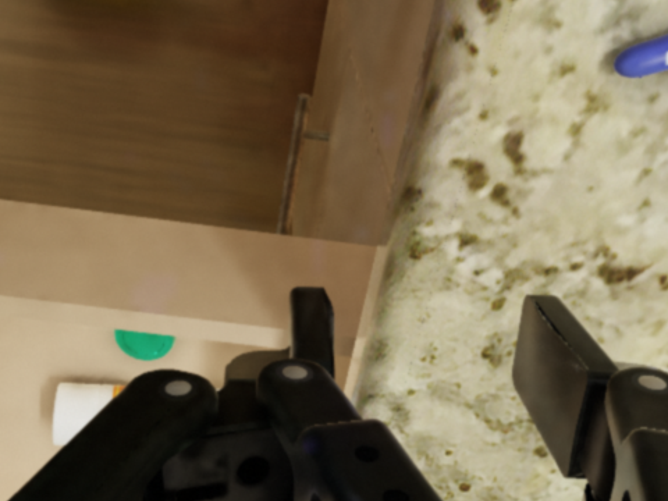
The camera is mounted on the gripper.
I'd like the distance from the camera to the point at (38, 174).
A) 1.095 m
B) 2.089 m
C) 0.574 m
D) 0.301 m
A) 1.095 m
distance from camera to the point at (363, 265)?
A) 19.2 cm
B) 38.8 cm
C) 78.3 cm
B) 38.8 cm
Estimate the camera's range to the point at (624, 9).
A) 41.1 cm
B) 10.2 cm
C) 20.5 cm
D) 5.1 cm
C) 20.5 cm
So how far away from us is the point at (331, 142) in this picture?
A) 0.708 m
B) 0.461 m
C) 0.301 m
A) 0.708 m
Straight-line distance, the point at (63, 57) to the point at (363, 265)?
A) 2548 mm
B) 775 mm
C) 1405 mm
B) 775 mm
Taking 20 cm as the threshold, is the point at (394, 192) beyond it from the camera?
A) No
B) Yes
B) Yes
